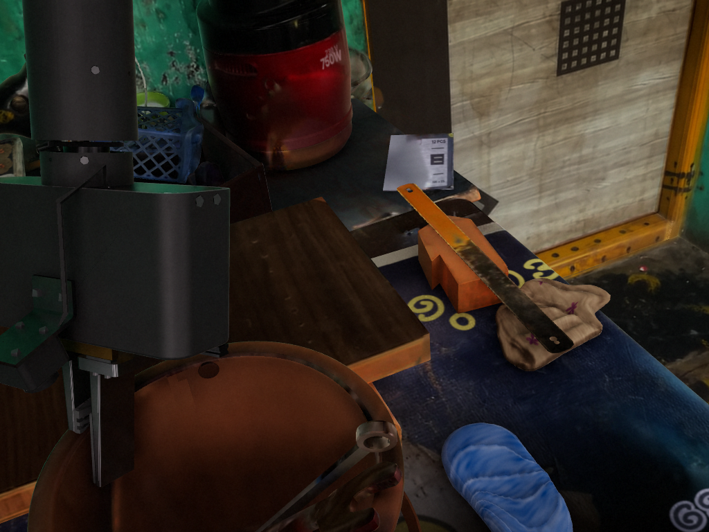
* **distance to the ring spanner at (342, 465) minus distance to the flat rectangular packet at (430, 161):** -0.622m
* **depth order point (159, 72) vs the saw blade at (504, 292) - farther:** Point (159, 72)
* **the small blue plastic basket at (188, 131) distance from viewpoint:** 0.784m
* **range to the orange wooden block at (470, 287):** 0.689m
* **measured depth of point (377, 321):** 0.509m
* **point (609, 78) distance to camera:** 1.702m
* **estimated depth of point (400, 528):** 0.524m
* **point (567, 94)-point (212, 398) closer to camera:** Point (212, 398)
